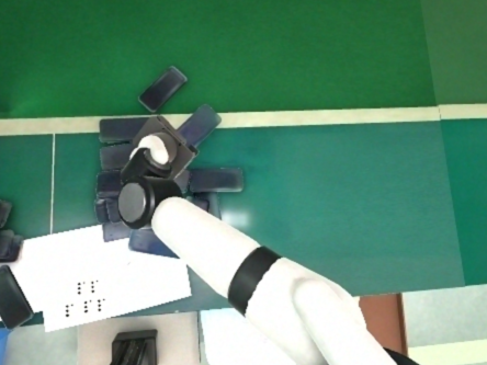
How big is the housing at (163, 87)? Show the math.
True size ≈ 11.6 cm
Opposite edges: (145, 106), (179, 72)
Apparent size = √((179 - 145)² + (106 - 72)²) = 48 px
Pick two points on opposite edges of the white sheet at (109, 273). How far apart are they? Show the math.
True size ≈ 14.6 cm
Opposite edges: (103, 243), (119, 314)
Apparent size = √((119 - 103)² + (314 - 243)²) = 73 px
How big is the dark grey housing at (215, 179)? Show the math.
True size ≈ 11.7 cm
Opposite edges: (189, 179), (242, 179)
Apparent size = 242 - 189 = 53 px
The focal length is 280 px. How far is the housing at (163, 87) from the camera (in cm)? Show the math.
Depth = focal length × true size / apparent size = 280 × 11.6 / 48 = 67.7 cm
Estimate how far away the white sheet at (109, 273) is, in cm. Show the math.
Depth = focal length × true size / apparent size = 280 × 14.6 / 73 = 56.0 cm
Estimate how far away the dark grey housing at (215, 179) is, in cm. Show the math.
Depth = focal length × true size / apparent size = 280 × 11.7 / 53 = 61.8 cm
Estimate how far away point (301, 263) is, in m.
0.617
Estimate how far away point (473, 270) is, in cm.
64.9
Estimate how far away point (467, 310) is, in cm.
141.3
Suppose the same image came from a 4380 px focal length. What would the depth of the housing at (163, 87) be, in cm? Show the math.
Depth = focal length × true size / apparent size = 4380 × 11.6 / 48 = 1058.5 cm
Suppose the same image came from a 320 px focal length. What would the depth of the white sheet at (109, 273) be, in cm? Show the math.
Depth = focal length × true size / apparent size = 320 × 14.6 / 73 = 64.0 cm
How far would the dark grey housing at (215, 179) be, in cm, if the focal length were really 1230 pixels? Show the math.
Depth = focal length × true size / apparent size = 1230 × 11.7 / 53 = 271.5 cm
